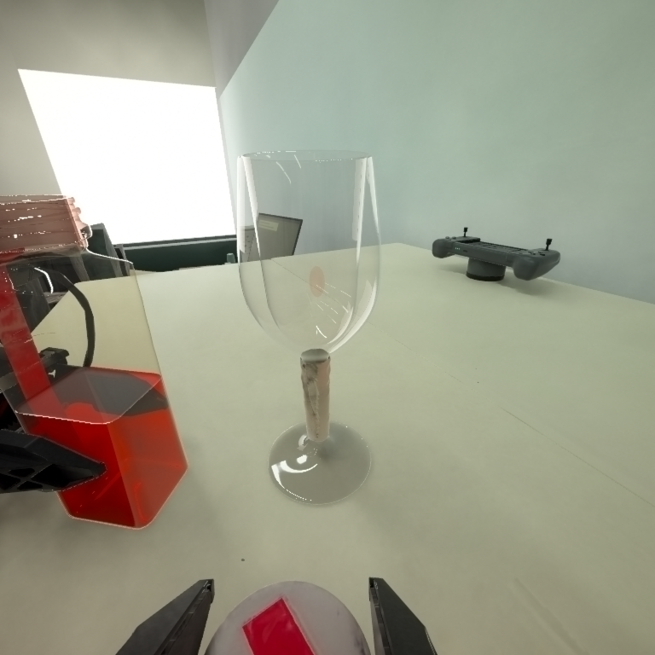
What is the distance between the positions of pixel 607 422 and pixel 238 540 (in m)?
0.268

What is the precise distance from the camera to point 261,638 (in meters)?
0.071

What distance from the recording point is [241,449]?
21.4cm

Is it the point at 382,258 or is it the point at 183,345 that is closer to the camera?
the point at 183,345

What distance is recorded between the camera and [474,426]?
23.0 cm

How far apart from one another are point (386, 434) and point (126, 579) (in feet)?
0.537

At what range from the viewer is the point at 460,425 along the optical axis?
0.231m

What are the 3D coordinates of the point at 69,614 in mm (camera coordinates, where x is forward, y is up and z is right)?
(133, -124, -111)

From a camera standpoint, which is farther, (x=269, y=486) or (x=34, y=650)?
(x=269, y=486)

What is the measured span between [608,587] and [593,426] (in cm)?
12.1

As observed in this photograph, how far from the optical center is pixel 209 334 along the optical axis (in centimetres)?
38.0

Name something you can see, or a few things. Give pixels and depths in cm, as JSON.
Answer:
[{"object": "clear wine glass", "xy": [327, 232], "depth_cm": 11.5}, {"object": "dark grey cylinder", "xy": [487, 268], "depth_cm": 54.4}, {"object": "dark grey game controller", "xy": [471, 248], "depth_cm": 55.1}]

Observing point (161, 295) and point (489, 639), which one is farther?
point (161, 295)

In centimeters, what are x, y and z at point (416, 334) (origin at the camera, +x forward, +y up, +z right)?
(36.8, -0.9, 10.6)

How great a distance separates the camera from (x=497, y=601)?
0.134m

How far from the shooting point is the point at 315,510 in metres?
0.173

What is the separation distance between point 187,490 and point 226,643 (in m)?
0.134

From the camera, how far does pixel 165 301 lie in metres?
0.493
